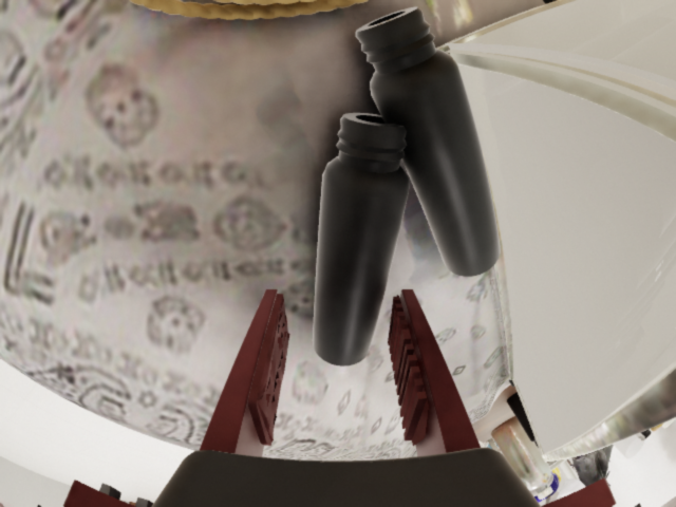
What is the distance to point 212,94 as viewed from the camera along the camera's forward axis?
0.065 meters

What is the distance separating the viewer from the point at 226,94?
66 millimetres

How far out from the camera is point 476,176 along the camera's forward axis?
75 mm

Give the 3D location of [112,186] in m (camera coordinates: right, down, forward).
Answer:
(-0.063, -0.019, 0.069)

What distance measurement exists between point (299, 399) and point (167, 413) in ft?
0.201

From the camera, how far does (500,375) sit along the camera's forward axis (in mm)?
255

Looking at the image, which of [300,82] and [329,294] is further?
[329,294]

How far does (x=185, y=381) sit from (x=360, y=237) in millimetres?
87

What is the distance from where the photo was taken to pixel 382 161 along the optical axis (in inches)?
2.68

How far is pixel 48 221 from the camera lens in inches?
2.40

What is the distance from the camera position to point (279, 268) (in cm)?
10.4

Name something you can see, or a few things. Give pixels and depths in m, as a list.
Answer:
- black container [378, 205]: 0.072 m

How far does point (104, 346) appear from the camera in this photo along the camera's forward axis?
8.0cm

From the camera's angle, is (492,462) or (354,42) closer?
(492,462)

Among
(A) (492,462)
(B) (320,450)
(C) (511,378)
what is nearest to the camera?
(A) (492,462)

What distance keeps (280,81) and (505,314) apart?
17.1 centimetres

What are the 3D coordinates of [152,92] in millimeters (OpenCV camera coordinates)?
(-46, -40, 59)

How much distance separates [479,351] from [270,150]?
0.190m
